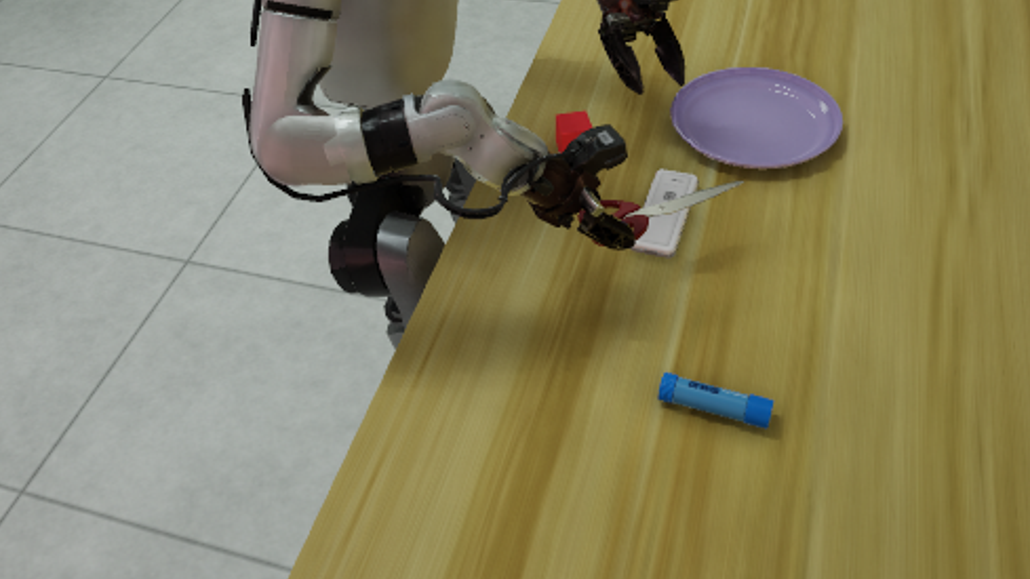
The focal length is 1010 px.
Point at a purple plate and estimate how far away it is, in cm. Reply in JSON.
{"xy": [744, 129], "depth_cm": 121.4}
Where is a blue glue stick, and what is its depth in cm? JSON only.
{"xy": [725, 403], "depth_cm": 90.1}
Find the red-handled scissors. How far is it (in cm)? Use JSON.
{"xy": [628, 209], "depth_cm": 101.4}
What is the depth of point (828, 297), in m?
1.010
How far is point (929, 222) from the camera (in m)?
1.075
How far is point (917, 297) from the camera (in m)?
0.999
